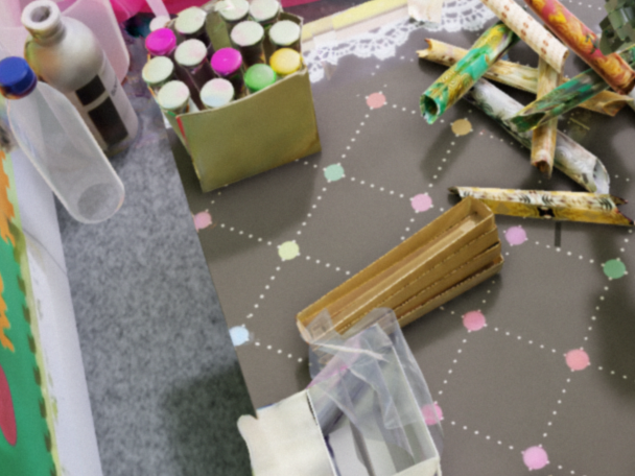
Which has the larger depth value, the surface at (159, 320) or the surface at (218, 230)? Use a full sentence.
Looking at the surface at (159, 320) and the surface at (218, 230), the one further back is the surface at (159, 320).
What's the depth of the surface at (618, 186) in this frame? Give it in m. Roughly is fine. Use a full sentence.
From the viewpoint of this photo, the surface at (618, 186) is 0.69 m away.
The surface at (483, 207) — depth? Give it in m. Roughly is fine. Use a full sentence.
In this image, the depth of the surface at (483, 207) is roughly 0.65 m.
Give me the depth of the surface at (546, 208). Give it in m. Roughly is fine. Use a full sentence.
The estimated depth of the surface at (546, 208) from the camera is 0.68 m.
